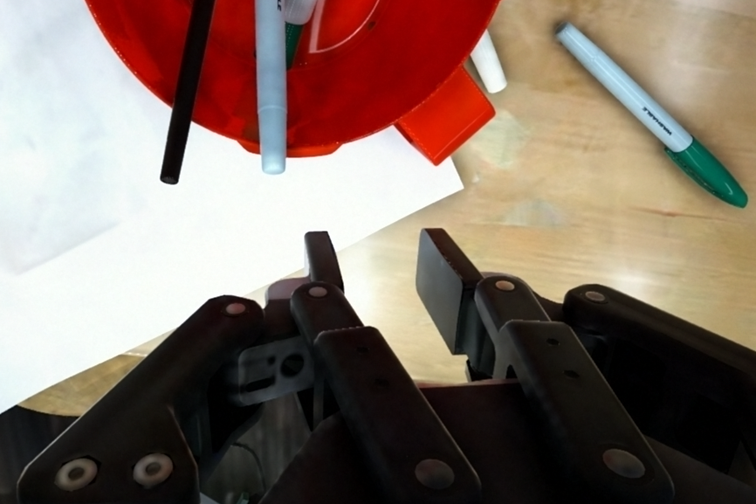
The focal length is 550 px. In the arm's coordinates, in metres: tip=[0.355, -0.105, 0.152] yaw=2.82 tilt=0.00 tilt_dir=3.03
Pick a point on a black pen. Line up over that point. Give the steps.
Black pen: pixel (184, 82)
Where the gripper would land: (328, 163)
Offset right in the picture ≈ -0.058 m
Offset up in the picture ≈ 0.049 m
Picture right, in the arm's axes = (cos(yaw), sin(yaw)) = (cos(2.82), sin(2.82)) = (-0.949, 0.316)
Picture up, in the arm's axes = (-sin(yaw), cos(yaw)) = (-0.316, -0.949)
Move = offset right × picture right + offset up × picture up = -0.058 × (-0.949, 0.316) + 0.049 × (-0.316, -0.949) = (0.040, -0.065) m
New position = tip + move = (0.355, -0.105) + (0.040, -0.065) = (0.395, -0.170) m
Length of the move = √(0.040² + (-0.065)²) = 0.076 m
Lined up to begin with (within 0.02 m)? 0.076 ≥ 0.02, so no
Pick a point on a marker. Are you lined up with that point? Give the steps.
Marker: pixel (268, 123)
Where the gripper would land: (328, 163)
Offset right in the picture ≈ -0.031 m
Offset up in the picture ≈ 0.036 m
Picture right, in the arm's axes = (cos(yaw), sin(yaw)) = (cos(2.82), sin(2.82)) = (-0.949, 0.316)
Picture up, in the arm's axes = (-sin(yaw), cos(yaw)) = (-0.316, -0.949)
Move = offset right × picture right + offset up × picture up = -0.031 × (-0.949, 0.316) + 0.036 × (-0.316, -0.949) = (0.018, -0.044) m
New position = tip + move = (0.355, -0.105) + (0.018, -0.044) = (0.373, -0.149) m
Length of the move = √(0.018² + (-0.044)²) = 0.048 m
Lined up (within 0.02 m)? 0.048 ≥ 0.02, so no
